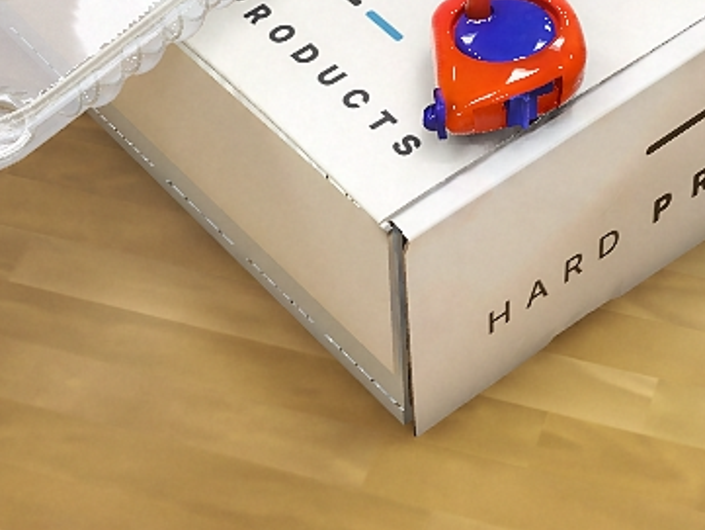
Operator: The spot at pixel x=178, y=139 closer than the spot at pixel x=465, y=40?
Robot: no
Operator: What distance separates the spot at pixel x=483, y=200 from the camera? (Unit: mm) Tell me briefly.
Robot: The spot at pixel x=483, y=200 sits about 642 mm away.
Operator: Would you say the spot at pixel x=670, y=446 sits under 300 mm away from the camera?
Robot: no
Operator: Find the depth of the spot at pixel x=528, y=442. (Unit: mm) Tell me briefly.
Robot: That's 706 mm.
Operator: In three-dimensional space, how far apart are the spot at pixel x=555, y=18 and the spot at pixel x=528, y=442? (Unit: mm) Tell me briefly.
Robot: I'd say 161 mm.
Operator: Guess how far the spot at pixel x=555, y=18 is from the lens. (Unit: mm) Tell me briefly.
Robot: It's roughly 655 mm from the lens.
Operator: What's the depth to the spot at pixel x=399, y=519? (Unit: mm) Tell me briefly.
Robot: It's 689 mm away.
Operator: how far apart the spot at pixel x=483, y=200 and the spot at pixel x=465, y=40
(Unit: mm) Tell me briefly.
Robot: My estimate is 55 mm.
